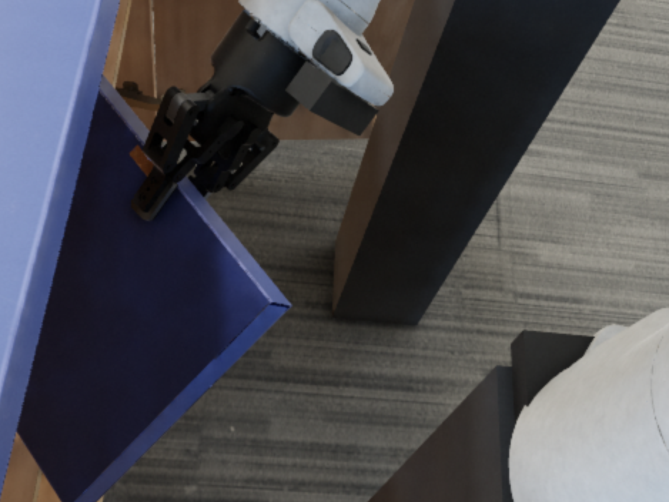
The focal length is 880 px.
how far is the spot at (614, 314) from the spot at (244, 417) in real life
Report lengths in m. around 0.66 m
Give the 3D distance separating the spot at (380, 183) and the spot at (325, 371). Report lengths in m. around 0.41 m
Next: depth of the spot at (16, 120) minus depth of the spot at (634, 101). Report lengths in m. around -1.30 m
